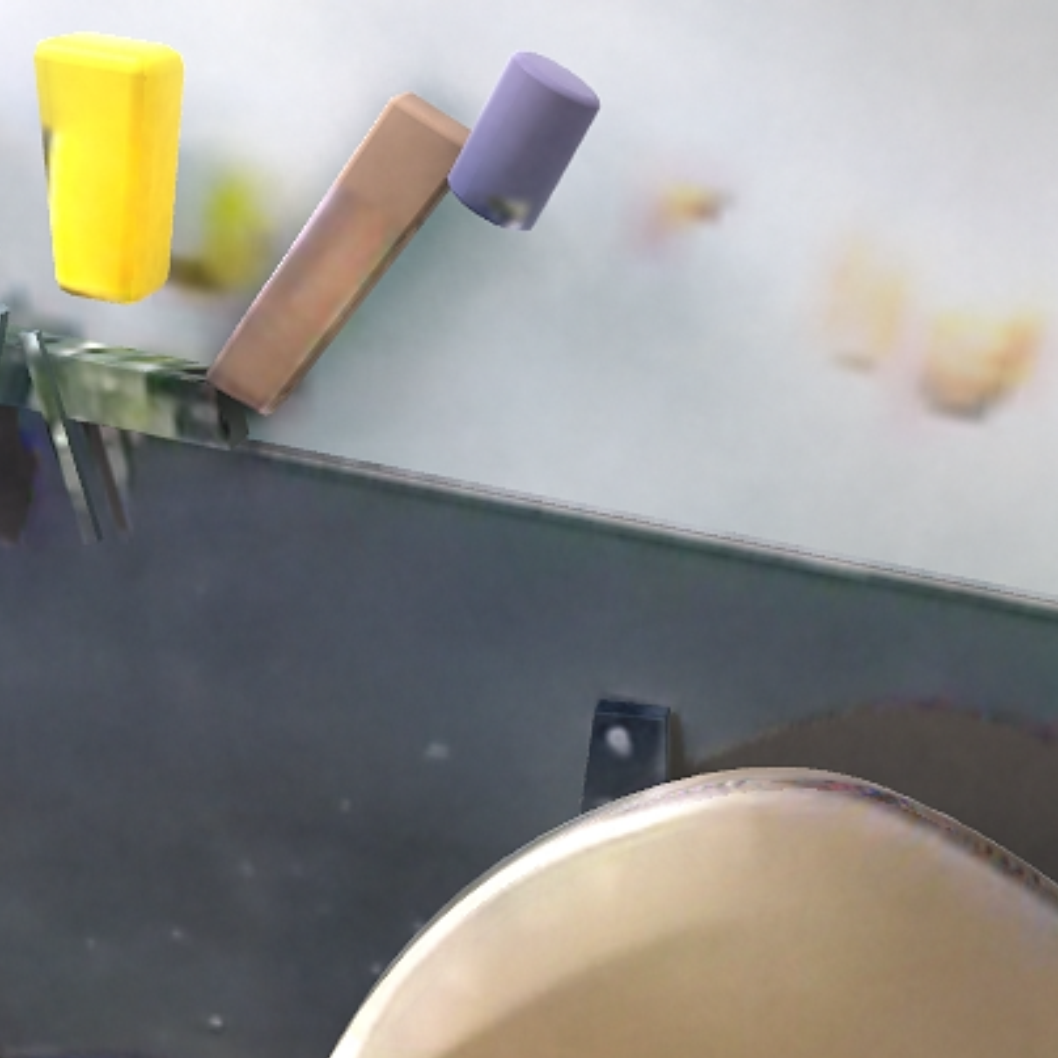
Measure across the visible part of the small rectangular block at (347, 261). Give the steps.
Actual span: about 2.3 cm
Opposite edges: (301, 230), (378, 282)
Apparent span = sqrt((378 - 301)^2 + (282 - 230)^2) = 93 px
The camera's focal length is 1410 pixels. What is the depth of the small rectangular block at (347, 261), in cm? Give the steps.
Depth = focal length * actual span / apparent span = 1410 * 2.3 / 93 = 34.9 cm
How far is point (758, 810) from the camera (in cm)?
34.8
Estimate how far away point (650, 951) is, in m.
0.344
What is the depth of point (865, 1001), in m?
0.347
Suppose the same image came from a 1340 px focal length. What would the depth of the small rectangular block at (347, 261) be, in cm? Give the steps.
Depth = focal length * actual span / apparent span = 1340 * 2.3 / 93 = 33.1 cm
